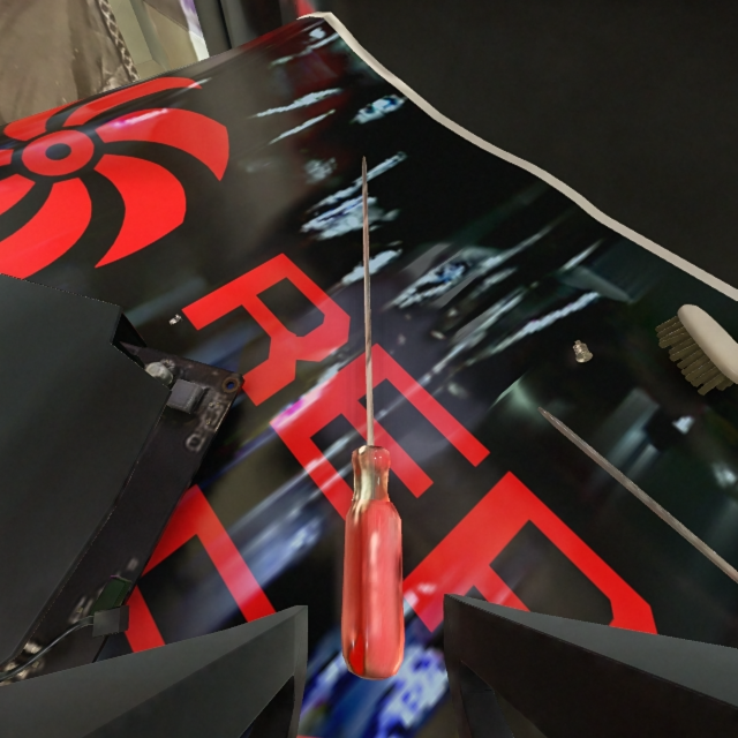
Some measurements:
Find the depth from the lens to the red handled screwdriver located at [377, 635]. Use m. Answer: 0.088m.
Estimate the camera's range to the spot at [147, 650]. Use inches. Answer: 1.7in.
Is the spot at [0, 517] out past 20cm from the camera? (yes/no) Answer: No.
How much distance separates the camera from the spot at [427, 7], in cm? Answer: 27.2cm.
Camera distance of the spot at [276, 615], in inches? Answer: 2.8in.
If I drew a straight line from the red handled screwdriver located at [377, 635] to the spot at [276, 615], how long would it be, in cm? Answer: 3.1cm.
